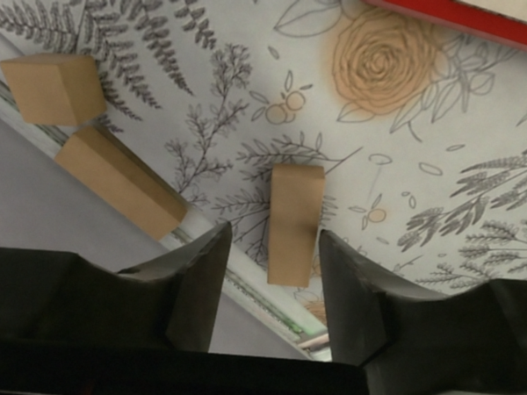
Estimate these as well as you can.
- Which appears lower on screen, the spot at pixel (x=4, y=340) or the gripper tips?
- The spot at pixel (x=4, y=340)
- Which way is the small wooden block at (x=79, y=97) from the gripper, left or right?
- Left
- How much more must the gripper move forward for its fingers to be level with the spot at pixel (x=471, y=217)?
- 1.5 cm
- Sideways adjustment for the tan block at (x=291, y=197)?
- Right: 0.6 cm
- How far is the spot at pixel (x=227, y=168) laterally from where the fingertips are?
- Left: 2.7 cm
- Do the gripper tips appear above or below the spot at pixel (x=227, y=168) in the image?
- Below
